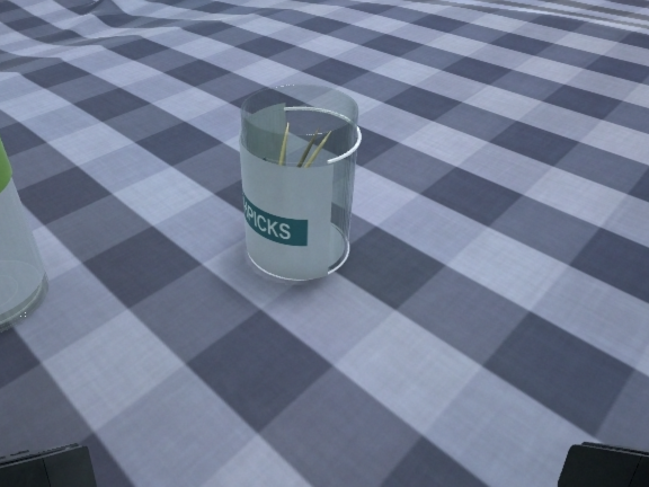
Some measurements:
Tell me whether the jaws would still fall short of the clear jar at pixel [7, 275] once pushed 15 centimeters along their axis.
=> nope
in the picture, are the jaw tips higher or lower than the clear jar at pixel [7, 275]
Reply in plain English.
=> The jaw tips are lower in the picture.
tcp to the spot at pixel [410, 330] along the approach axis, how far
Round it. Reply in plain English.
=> The along-axis distance from the fingertips to the spot at pixel [410, 330] works out to 11 centimeters.
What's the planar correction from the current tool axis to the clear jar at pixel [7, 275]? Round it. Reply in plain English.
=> The sideways and vertical offset from the gripper's axis to the clear jar at pixel [7, 275] is 11 centimeters to the left and 3 centimeters down.
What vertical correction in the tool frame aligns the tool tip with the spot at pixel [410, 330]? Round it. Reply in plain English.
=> The TCP, moving up or down in the end effector's frame to center on the spot at pixel [410, 330], needs to go 5 centimeters down.
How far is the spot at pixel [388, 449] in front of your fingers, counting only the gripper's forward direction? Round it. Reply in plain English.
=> The spot at pixel [388, 449] lies ahead of the gripper tips, along the gripper axis, by 6 centimeters.
